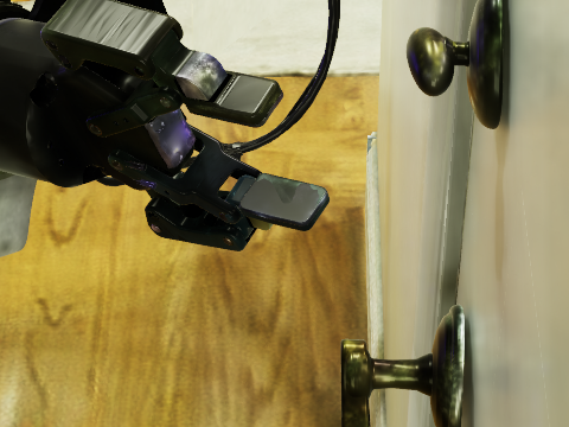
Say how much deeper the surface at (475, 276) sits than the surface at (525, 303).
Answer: about 17.3 centimetres
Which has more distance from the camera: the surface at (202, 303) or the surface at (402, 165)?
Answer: the surface at (202, 303)
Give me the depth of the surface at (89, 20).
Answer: about 68.5 centimetres
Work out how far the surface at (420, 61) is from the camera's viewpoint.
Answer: about 60.7 centimetres
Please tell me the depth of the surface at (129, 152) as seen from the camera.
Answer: about 73.9 centimetres
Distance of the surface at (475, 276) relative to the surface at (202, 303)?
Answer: about 130.6 centimetres
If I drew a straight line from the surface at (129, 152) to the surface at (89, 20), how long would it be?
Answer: about 7.8 centimetres
